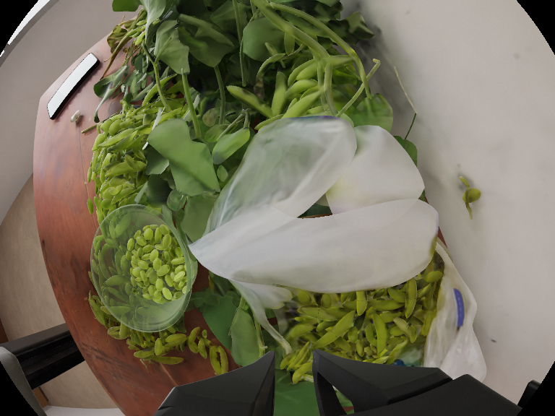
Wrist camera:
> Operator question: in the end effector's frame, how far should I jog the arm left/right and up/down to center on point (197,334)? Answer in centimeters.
Left: 10.0 cm and down: 5.0 cm.
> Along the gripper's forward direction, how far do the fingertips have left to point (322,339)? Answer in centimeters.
8.1 cm.
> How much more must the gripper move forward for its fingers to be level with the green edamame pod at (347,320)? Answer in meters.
0.080 m.
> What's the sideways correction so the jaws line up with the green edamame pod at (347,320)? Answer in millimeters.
Right: 55 mm.
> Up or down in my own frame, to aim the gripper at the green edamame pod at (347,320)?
Down.
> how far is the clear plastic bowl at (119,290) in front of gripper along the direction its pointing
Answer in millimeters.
78 mm.
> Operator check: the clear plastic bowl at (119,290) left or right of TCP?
Left.
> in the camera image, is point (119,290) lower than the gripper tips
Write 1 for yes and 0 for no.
0.
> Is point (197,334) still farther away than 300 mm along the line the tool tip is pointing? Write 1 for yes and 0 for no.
0
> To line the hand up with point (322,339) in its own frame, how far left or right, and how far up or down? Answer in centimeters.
Right: 3.3 cm and down: 3.0 cm.
